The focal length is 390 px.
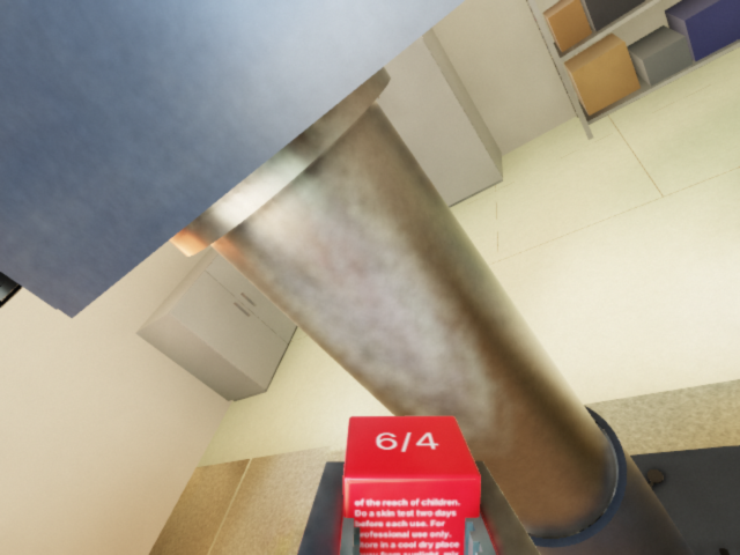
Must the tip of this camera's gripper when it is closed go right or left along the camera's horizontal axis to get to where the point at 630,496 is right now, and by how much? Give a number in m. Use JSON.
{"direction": "right", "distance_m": 0.232}

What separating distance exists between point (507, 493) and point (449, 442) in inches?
12.02

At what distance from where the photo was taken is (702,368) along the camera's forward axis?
1.148 metres

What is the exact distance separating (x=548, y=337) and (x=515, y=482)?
1389 mm

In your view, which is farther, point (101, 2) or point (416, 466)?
point (101, 2)

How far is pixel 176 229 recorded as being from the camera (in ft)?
0.599

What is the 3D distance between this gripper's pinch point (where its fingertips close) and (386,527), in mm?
16

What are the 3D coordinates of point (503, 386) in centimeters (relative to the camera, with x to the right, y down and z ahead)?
(9.2, 7.6, 27.0)

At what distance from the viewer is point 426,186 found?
0.772ft

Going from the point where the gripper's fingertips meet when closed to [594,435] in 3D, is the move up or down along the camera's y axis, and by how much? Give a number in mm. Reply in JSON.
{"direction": "down", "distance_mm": 90}

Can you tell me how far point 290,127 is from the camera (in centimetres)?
13.7

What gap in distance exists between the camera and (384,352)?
24.1 cm

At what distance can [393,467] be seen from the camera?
0.070 meters

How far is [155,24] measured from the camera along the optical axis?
0.125 meters

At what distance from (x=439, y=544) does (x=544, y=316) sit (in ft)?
5.735

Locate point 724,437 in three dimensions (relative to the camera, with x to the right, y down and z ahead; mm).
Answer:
(913, 412, 1004)

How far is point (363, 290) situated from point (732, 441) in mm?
1271

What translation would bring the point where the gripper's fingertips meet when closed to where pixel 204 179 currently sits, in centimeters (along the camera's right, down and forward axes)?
(-7.6, -9.2, 7.8)

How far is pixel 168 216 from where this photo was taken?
178mm

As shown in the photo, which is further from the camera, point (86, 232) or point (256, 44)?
point (86, 232)

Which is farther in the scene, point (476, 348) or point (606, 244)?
point (606, 244)

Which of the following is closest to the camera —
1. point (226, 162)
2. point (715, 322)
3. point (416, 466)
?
point (416, 466)

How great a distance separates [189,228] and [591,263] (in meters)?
1.844

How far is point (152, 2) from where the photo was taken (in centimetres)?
12.1

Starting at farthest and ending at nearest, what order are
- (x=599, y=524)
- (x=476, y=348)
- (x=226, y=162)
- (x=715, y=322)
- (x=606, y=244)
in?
(x=606, y=244) > (x=715, y=322) > (x=599, y=524) > (x=476, y=348) > (x=226, y=162)

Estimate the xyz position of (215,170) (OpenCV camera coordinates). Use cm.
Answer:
(-6.2, -4.3, 15.6)

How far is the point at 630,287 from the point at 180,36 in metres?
1.733
